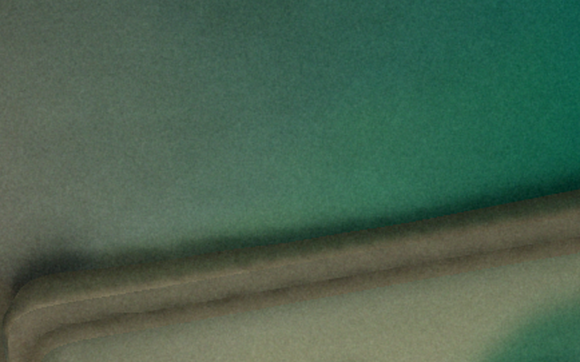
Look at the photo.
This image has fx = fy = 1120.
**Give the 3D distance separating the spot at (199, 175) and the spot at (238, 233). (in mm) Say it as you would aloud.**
Seven millimetres

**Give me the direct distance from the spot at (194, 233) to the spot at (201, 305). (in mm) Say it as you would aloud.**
Six millimetres

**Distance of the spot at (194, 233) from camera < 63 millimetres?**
No

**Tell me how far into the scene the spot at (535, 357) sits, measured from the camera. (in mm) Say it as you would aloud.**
One hundred millimetres

